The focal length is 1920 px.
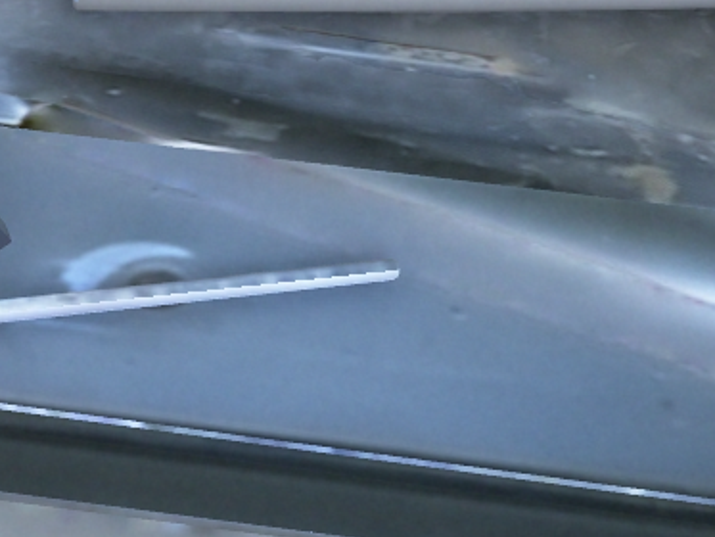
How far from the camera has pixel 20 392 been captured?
41.7 cm

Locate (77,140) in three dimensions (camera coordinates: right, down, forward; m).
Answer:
(-0.074, -0.033, 0.504)

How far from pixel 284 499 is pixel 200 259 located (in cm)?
8.7

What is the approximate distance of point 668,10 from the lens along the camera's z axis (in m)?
0.61

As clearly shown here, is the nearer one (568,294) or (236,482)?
(236,482)

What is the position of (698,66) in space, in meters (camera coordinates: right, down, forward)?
(0.104, -0.061, 0.585)

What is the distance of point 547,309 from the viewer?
0.47m

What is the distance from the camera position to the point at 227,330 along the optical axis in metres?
0.44

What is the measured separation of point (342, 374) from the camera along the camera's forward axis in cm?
43.5

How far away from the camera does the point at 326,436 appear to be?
41.7cm

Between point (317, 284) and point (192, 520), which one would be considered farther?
point (317, 284)

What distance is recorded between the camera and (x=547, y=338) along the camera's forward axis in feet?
1.50

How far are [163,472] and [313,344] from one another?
0.190 ft

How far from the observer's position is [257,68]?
21.77 inches

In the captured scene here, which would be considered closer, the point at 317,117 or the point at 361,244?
the point at 361,244

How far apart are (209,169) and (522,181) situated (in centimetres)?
8.5

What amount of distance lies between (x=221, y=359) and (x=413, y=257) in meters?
0.07
